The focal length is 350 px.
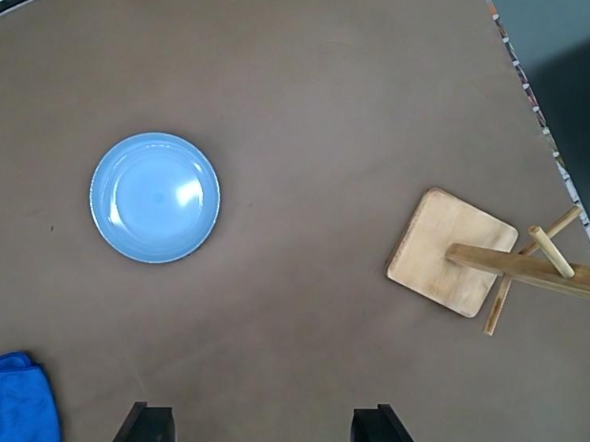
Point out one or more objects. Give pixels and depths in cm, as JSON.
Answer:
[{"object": "light wooden mug rack", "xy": [444, 269], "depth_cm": 58.3}, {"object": "blue cloth", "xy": [9, 394], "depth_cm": 49.0}]

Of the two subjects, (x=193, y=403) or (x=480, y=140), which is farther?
(x=480, y=140)

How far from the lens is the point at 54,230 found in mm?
518

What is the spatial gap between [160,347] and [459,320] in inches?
19.15

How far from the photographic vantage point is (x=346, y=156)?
57.1 cm

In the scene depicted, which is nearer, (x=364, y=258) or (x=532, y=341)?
(x=364, y=258)

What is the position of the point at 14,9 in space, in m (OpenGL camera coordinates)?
(-0.438, 0.331, -0.501)

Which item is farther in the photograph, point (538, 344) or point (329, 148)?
point (538, 344)

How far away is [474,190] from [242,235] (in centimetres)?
37.9

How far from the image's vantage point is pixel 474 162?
0.597 metres

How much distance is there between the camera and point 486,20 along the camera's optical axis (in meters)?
0.592

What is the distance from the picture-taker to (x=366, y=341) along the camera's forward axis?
0.585 meters

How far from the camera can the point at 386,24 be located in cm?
57.3

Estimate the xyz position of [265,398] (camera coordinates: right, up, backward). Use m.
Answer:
(-0.050, -0.291, -0.567)

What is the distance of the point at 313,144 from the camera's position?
565 mm

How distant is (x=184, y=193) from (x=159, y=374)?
0.971ft

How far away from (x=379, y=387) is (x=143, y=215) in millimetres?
472

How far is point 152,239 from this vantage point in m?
0.532
